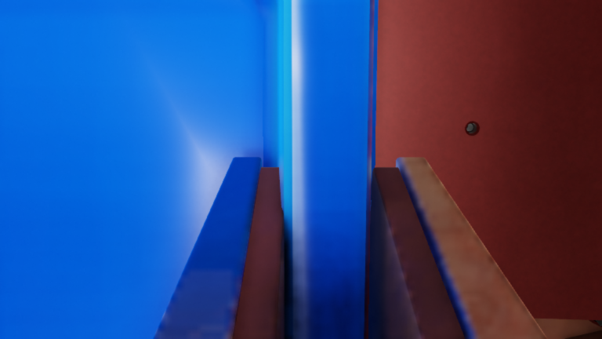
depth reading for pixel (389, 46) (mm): 555
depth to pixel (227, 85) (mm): 84
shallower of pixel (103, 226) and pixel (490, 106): pixel (103, 226)
